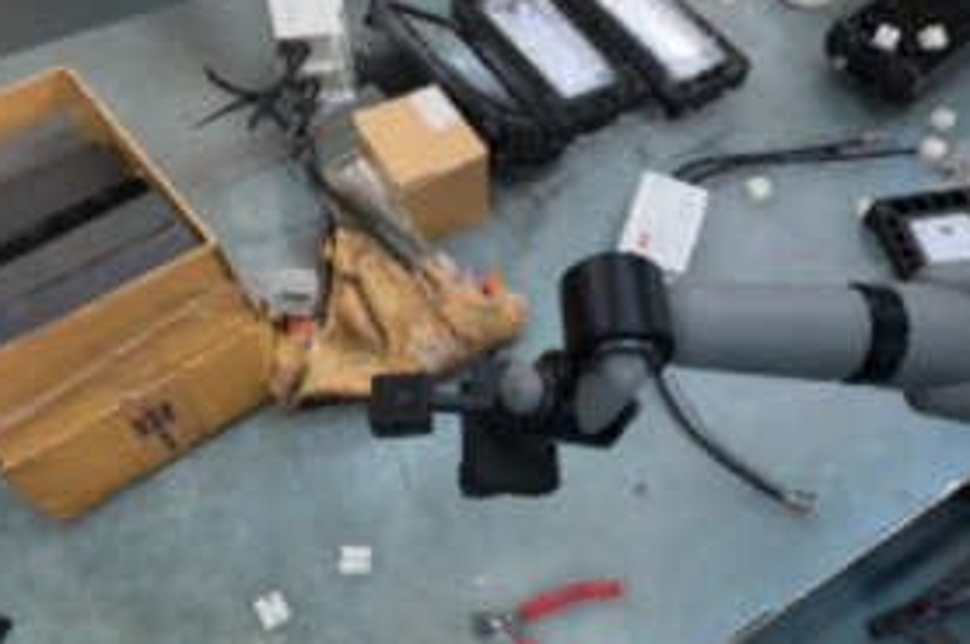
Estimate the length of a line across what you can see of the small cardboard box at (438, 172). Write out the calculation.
Physical size ~ 15.4 cm
Edge pixels: (386, 101), (476, 223)
Apparent size = sqrt((476 - 386)**2 + (223 - 101)**2) = 152 px
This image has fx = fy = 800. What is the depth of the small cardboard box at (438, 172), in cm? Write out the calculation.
Distance from the camera = focal length * physical size / apparent size = 800 * 15.4 / 152 = 81.1 cm
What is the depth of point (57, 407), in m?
0.59
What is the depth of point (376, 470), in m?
0.74
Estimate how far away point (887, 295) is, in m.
0.48
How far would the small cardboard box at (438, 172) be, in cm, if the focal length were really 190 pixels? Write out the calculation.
Distance from the camera = focal length * physical size / apparent size = 190 * 15.4 / 152 = 19.2 cm
